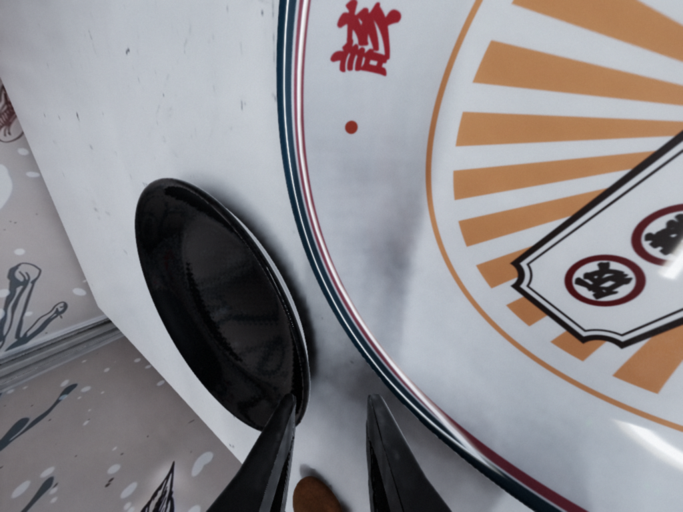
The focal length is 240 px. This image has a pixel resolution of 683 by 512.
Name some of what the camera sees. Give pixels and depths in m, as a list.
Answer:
- black plate [223,312]: 0.156 m

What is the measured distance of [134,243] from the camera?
0.728ft

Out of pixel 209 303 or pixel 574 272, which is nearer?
pixel 574 272

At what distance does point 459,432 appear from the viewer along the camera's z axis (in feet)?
0.221

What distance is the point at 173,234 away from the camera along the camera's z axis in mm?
152

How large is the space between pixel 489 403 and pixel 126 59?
226 mm

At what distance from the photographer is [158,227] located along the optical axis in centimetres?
15.0

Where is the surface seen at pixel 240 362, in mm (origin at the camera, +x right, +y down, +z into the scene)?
(-69, 73, 166)

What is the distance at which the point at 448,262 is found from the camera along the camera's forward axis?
6.5 centimetres

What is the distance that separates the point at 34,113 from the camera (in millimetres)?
268

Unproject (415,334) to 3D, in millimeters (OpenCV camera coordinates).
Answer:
(22, 24, 72)

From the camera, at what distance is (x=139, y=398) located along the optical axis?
38.2cm

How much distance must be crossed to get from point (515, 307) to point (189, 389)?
34.2 cm

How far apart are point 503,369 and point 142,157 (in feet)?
0.720

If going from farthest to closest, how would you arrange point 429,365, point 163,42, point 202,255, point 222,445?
point 222,445
point 202,255
point 163,42
point 429,365

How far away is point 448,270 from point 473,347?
0.075 feet

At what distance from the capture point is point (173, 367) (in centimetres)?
28.8

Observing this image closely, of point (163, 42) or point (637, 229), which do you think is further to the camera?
point (163, 42)
